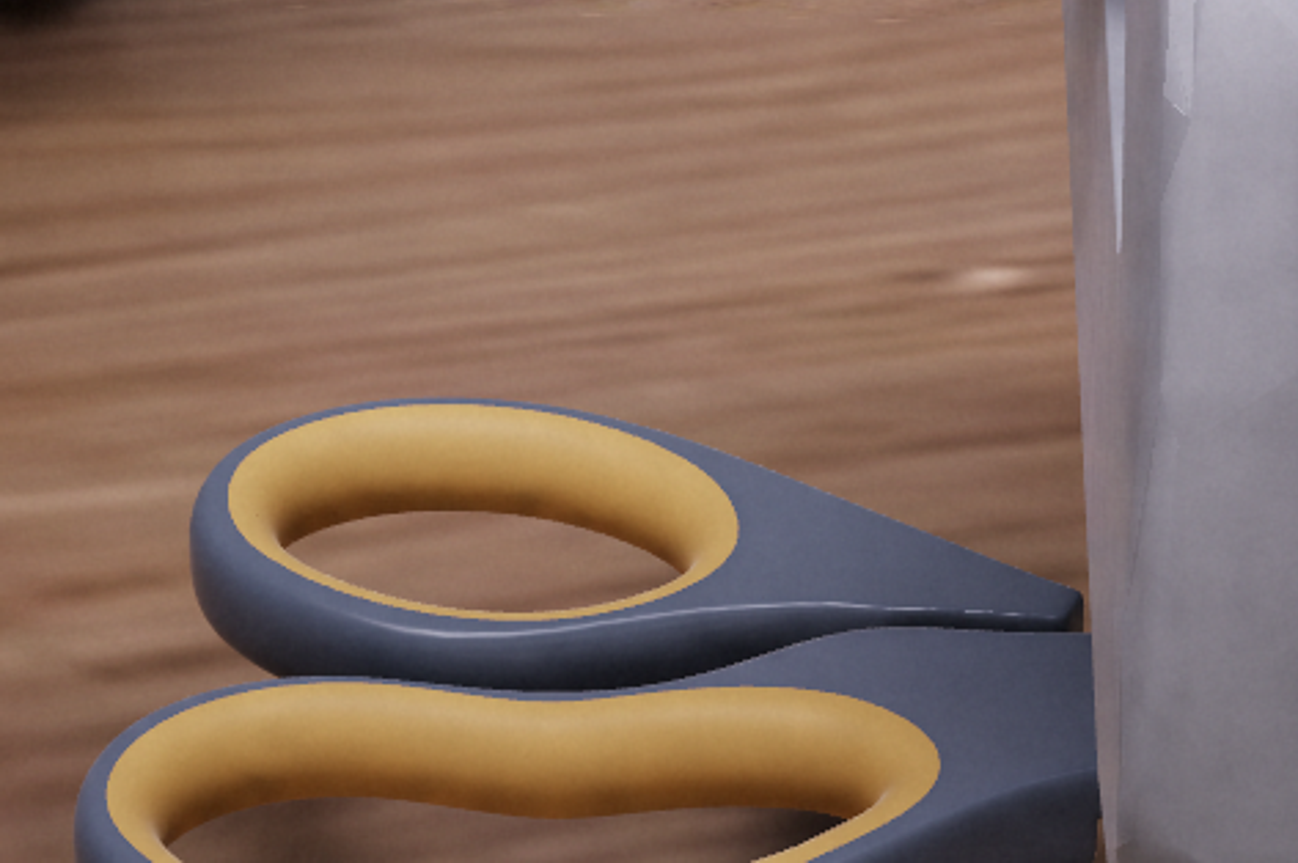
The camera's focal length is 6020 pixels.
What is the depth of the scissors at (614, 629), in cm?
51.2
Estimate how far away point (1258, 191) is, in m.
0.37
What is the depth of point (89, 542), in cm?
58.1
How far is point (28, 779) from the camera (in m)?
0.55
